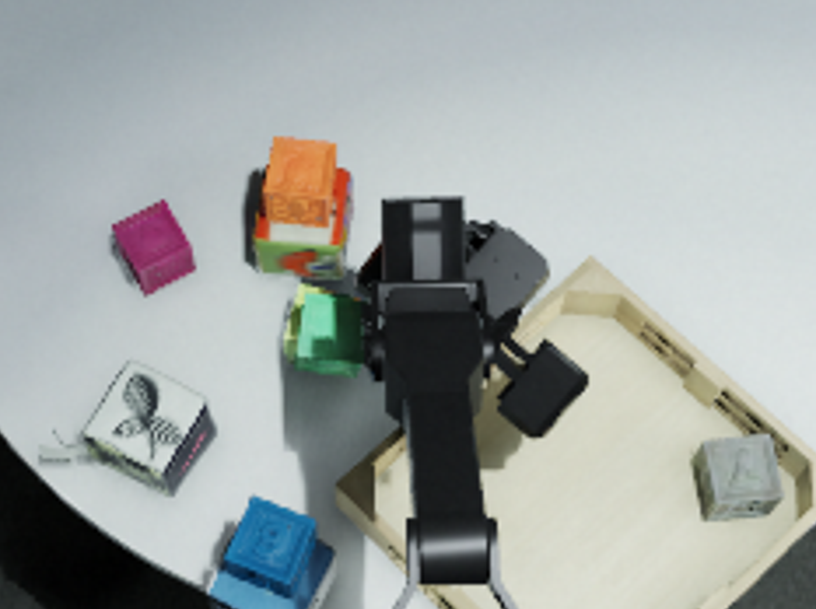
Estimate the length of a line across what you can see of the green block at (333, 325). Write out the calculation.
True span ~ 6.6 cm
Edge pixels: (327, 373), (337, 298)
Span in the image = sqrt((337 - 327)**2 + (373 - 298)**2) = 76 px
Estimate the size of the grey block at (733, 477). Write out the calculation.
True span ~ 6.9 cm
Edge pixels: (694, 482), (780, 473)
Span in the image = sqrt((780 - 694)**2 + (482 - 473)**2) = 86 px
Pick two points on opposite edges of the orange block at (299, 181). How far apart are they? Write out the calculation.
True span ~ 7.0 cm
Edge pixels: (295, 223), (303, 140)
Span in the image = sqrt((303 - 295)**2 + (223 - 140)**2) = 83 px
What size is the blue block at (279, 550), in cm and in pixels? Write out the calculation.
True span ~ 6.2 cm
Edge pixels: (235, 532), (308, 562)
Span in the image = sqrt((308 - 235)**2 + (562 - 532)**2) = 79 px
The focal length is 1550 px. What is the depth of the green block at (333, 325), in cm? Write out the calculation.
Distance = focal length * true span / span in the image = 1550 * 6.6 / 76 = 134.6 cm
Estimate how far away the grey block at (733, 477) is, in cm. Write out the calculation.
Distance = focal length * true span / span in the image = 1550 * 6.9 / 86 = 124.4 cm
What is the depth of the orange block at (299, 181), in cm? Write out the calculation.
Distance = focal length * true span / span in the image = 1550 * 7.0 / 83 = 130.7 cm
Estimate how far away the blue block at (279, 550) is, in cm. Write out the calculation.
Distance = focal length * true span / span in the image = 1550 * 6.2 / 79 = 121.6 cm
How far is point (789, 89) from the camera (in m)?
1.437
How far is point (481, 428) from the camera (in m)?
1.325
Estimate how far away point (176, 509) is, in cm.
132.2
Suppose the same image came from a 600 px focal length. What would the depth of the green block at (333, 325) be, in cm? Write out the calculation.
Distance = focal length * true span / span in the image = 600 * 6.6 / 76 = 52.1 cm
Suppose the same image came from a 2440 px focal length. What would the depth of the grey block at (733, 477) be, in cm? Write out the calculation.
Distance = focal length * true span / span in the image = 2440 * 6.9 / 86 = 195.8 cm
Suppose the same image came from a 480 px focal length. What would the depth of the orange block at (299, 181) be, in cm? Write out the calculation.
Distance = focal length * true span / span in the image = 480 * 7.0 / 83 = 40.5 cm
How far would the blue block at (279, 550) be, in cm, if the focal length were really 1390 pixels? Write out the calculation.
Distance = focal length * true span / span in the image = 1390 * 6.2 / 79 = 109.1 cm
